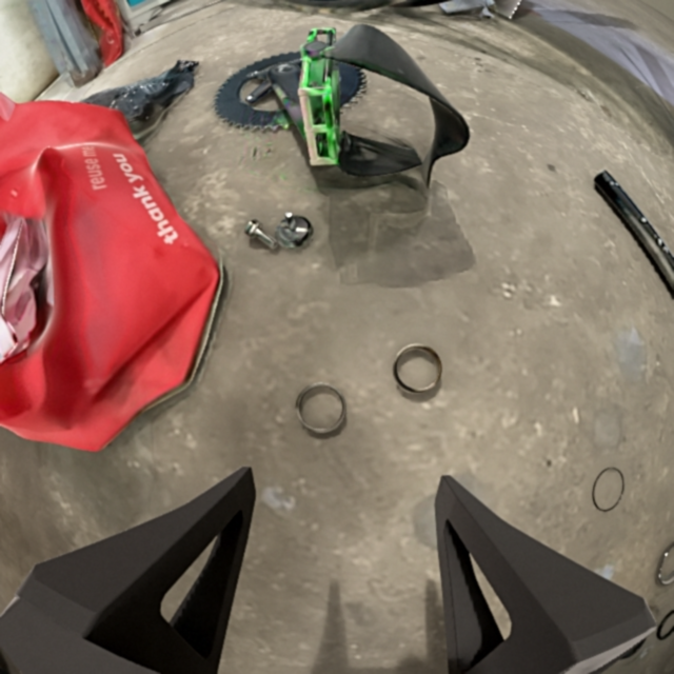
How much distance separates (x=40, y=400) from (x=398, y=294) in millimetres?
254

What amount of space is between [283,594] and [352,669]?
8.8cm

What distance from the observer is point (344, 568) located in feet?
0.66

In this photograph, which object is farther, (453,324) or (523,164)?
(523,164)

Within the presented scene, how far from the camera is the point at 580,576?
4.0cm

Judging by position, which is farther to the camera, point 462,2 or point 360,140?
point 462,2

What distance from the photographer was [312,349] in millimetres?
249

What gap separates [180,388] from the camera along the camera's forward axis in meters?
0.24

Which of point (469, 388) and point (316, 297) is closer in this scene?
point (469, 388)

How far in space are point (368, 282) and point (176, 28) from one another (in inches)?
30.08

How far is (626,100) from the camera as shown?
1.082ft

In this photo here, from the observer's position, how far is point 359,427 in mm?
231

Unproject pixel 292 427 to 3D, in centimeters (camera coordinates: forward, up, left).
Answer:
(23.4, -6.3, 3.1)

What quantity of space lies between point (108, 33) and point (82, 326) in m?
0.75

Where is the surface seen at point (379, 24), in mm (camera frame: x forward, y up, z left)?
(394, 513, -70)

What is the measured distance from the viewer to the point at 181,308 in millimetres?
242

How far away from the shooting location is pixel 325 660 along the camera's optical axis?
7.03 inches
